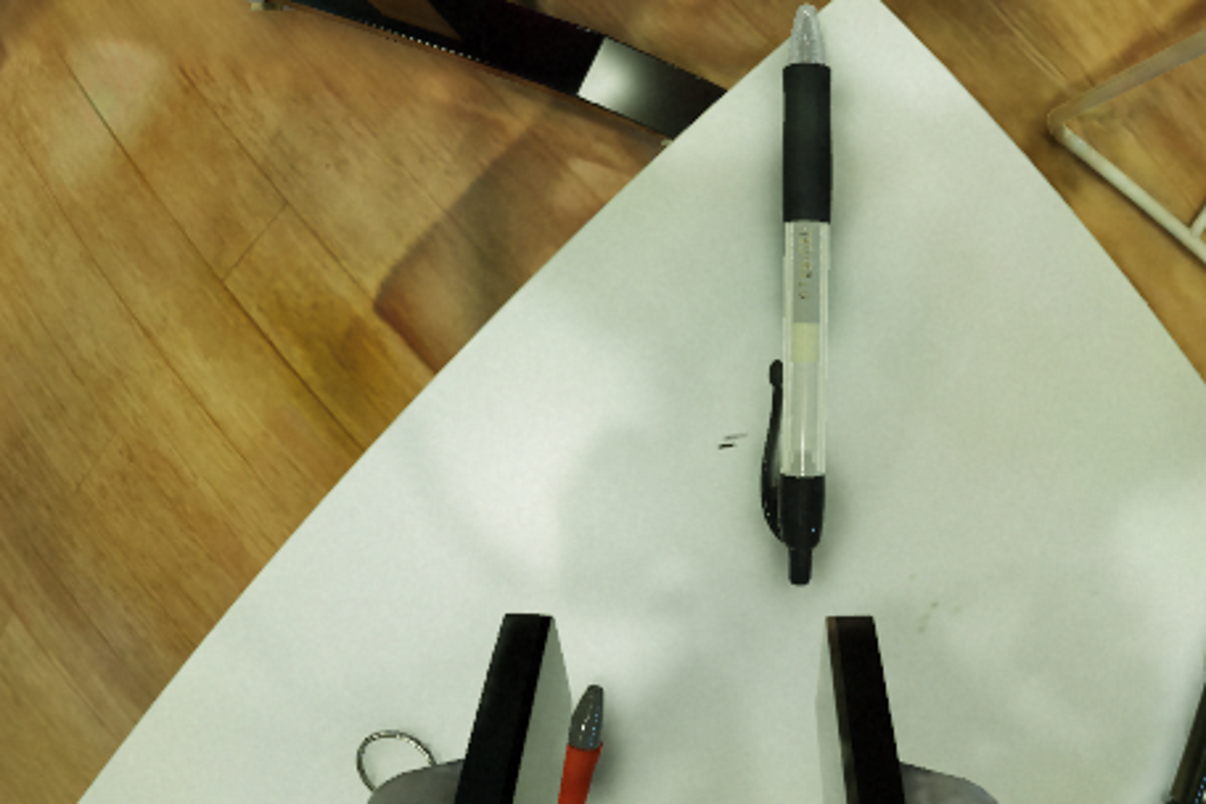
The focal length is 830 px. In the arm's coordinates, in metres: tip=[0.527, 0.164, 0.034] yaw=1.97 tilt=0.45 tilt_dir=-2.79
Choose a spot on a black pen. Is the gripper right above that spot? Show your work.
Black pen: pixel (810, 104)
Where the gripper would land: (697, 512)
Error right in the picture ≈ 0.027 m
Error up in the picture ≈ 0.099 m
Picture right, in the arm's axes = (cos(yaw), sin(yaw)) = (cos(1.97), sin(1.97)) = (-0.389, 0.921)
Picture up, in the arm's axes = (-sin(yaw), cos(yaw)) = (-0.921, -0.389)
Move = error right × picture right + error up × picture up = 0.027 × (-0.389, 0.921) + 0.099 × (-0.921, -0.389) = (-0.102, -0.014) m
Target = tip + move = (0.527, 0.164) + (-0.102, -0.014) = (0.425, 0.150) m
Distance to move = √((-0.102)² + (-0.014)²) = 0.103 m
Lined up (within 0.02 m)? 0.103 ≥ 0.02, so no
